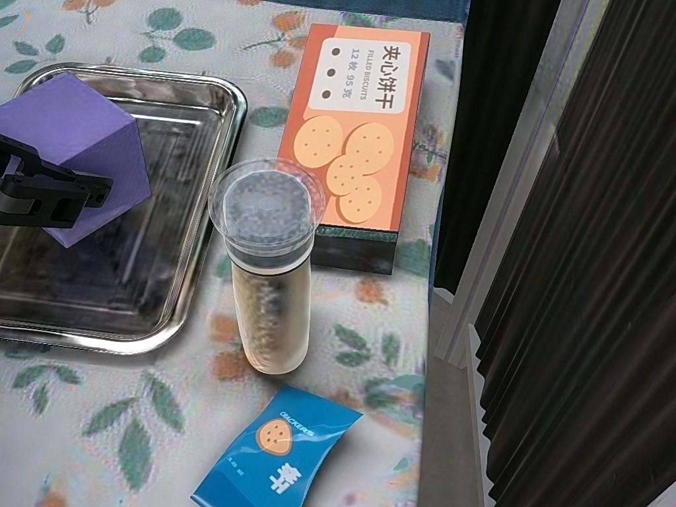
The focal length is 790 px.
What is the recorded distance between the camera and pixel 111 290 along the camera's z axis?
539mm

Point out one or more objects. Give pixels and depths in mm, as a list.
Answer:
- blue snack packet [269,451]: 453 mm
- beige bottle [260,308]: 432 mm

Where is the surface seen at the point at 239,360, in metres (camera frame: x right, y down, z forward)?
(-0.064, 0.069, 0.512)

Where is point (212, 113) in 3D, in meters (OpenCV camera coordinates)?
(-0.102, -0.113, 0.640)

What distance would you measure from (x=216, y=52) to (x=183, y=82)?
0.209 ft

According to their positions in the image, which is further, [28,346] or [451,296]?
[451,296]

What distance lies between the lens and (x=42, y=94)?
50.2 cm

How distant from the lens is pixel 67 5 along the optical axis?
2.365 ft

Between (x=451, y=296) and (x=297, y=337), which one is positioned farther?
(x=451, y=296)

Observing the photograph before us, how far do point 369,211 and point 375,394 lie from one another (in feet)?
0.392

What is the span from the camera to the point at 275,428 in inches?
18.13

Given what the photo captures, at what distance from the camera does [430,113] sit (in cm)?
64.6

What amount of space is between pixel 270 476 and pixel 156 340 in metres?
0.116

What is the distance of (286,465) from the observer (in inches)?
17.66

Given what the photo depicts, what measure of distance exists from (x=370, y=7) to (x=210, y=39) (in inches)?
5.88

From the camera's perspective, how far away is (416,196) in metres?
0.594

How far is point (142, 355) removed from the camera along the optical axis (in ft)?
1.683

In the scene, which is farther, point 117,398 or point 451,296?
point 451,296
